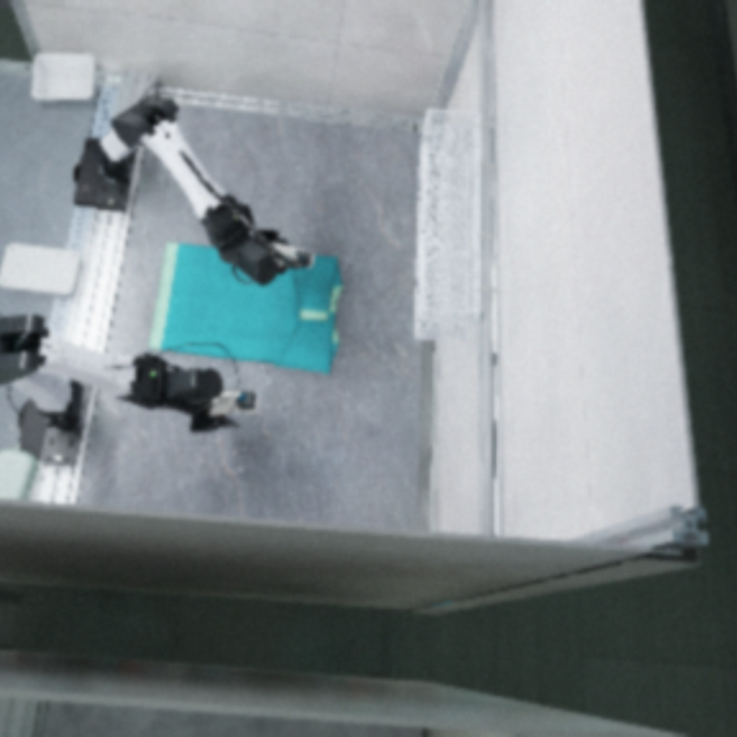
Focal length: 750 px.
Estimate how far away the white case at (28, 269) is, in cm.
162.3
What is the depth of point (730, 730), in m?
2.191
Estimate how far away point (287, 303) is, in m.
1.702
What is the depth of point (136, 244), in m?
1.726
